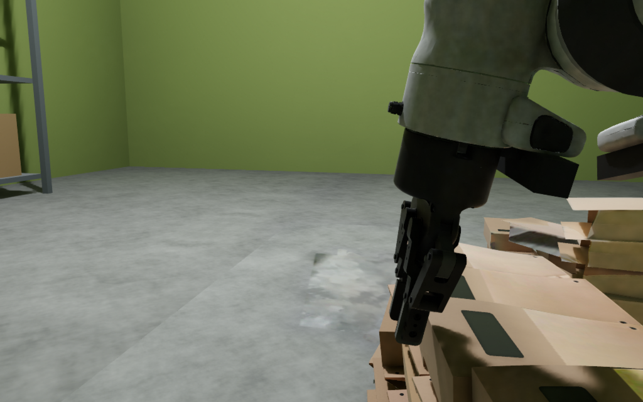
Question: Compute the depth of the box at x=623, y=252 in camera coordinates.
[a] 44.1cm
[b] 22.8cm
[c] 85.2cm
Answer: c

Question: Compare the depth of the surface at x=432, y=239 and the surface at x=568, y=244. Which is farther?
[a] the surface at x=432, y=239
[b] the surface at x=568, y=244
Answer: b

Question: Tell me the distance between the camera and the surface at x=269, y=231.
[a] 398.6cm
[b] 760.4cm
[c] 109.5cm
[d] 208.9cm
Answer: d

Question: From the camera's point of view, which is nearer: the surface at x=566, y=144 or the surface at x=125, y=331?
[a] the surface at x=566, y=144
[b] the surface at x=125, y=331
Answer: a

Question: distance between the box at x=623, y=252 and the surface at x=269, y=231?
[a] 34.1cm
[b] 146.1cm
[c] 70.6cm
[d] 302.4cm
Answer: b

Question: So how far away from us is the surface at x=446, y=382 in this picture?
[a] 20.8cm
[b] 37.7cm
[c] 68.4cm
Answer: b

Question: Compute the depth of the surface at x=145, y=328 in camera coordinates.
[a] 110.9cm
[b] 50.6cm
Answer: a

